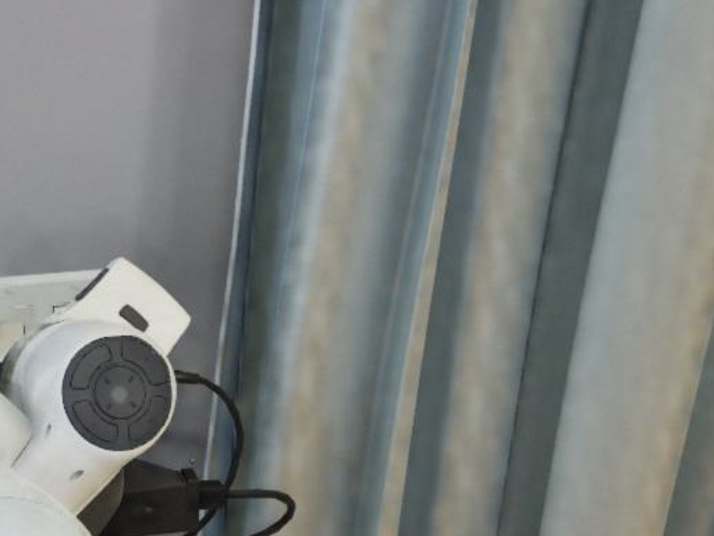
### Distance of the spot at (459, 210) from the lens? Answer in metres.
2.14 m

### Estimate the distance between the camera and the spot at (39, 344). Answer in metres.
1.95 m

### The spot at (333, 510) is how far from the camera? Answer in metres.
2.24 m

### quick q: the spot at (376, 365) under 5.1 m from the cam?
yes

